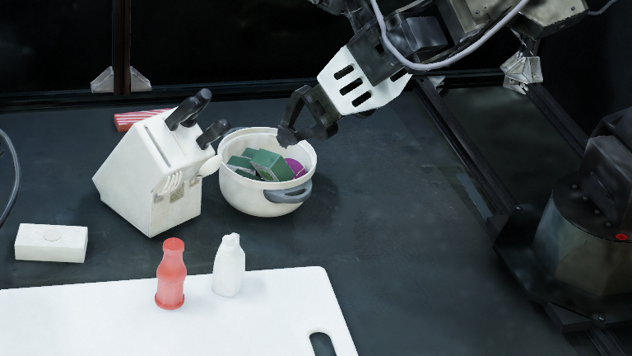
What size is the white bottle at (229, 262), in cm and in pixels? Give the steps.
Real size ~ 6.9 cm
Edge pixels: (225, 297), (233, 233)
Size in pixels = sqrt((233 - 225)**2 + (297 - 233)**2) = 64 px
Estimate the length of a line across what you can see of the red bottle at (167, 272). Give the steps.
Real size ~ 3.0 cm
Edge pixels: (156, 272), (186, 274)
Size in pixels = sqrt((186 - 156)**2 + (274 - 272)**2) = 30 px
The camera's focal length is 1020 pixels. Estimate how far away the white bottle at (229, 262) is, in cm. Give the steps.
Depth = focal length * real size / size in pixels = 1020 * 6.9 / 64 = 110.0 cm
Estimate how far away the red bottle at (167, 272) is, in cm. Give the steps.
Depth = focal length * real size / size in pixels = 1020 * 3.0 / 30 = 102.0 cm
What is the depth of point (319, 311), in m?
1.059
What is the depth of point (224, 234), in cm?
115.4
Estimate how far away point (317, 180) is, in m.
1.261
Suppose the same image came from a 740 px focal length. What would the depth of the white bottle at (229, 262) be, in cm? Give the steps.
Depth = focal length * real size / size in pixels = 740 * 6.9 / 64 = 79.8 cm
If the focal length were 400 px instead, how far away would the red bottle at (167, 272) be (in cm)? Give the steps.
Depth = focal length * real size / size in pixels = 400 * 3.0 / 30 = 40.0 cm
